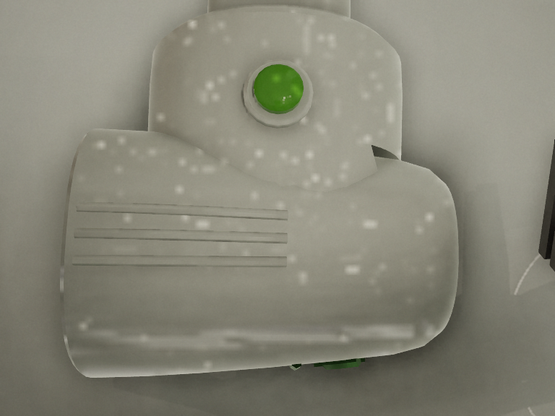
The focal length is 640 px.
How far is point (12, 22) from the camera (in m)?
0.139
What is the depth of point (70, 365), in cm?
12.9
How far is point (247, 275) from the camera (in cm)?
8.0
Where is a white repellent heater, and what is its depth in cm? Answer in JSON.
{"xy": [226, 227], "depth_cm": 8.0}
